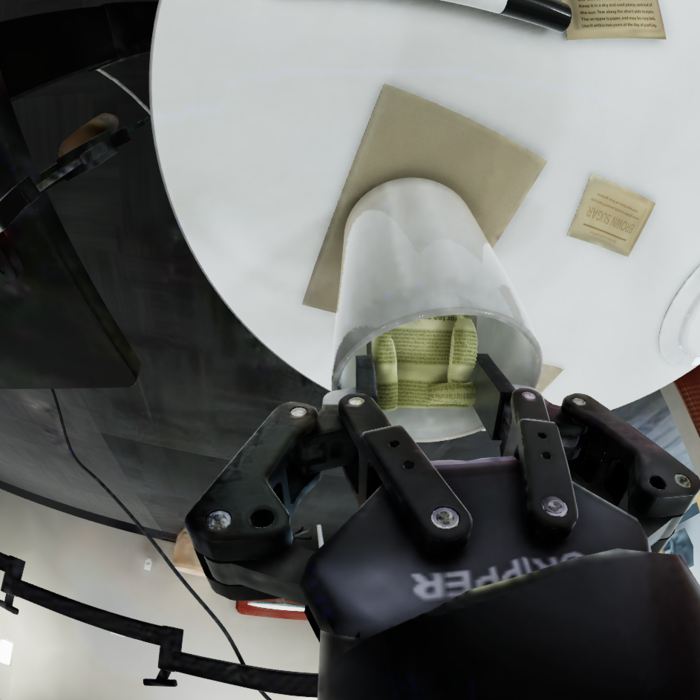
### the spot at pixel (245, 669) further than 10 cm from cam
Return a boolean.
true

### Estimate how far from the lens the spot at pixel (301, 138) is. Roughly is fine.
19 cm

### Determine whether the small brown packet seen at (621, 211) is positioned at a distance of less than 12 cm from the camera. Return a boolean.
false

